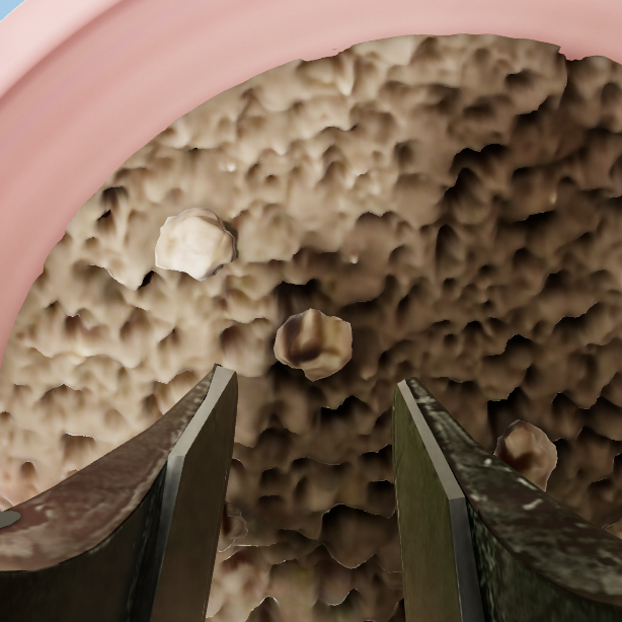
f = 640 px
1. How do the soil clod at (x=306, y=346) and pixel (x=472, y=524) compare, which is closer to the camera?
pixel (x=472, y=524)
2. So how far away from us is pixel (x=202, y=46) in this picture? Answer in inches.
6.1 inches
3. Determine the additional camera distance of pixel (x=250, y=98) over pixel (x=204, y=434). Answer in inches.
2.8 inches
4. Could you estimate how far pixel (x=47, y=258) is from the camera? Answer in inches.
7.1 inches
5. What's the depth to pixel (x=469, y=202)? Answer in inches.
7.0 inches
